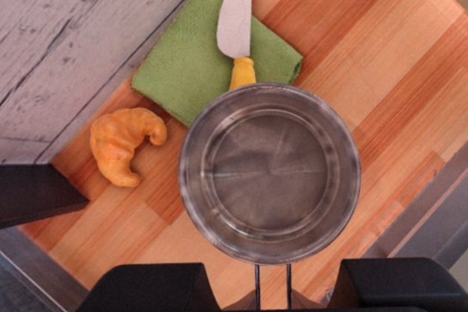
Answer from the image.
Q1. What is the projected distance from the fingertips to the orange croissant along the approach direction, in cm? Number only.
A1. 6.8

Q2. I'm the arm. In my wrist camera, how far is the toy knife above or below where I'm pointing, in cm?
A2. 14.8 up

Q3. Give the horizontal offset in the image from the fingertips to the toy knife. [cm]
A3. 3.3 to the left

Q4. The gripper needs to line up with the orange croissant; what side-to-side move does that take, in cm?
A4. 11.7 to the left

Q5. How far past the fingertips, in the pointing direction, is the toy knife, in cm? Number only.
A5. 10.5

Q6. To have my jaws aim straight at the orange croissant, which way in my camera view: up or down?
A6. up

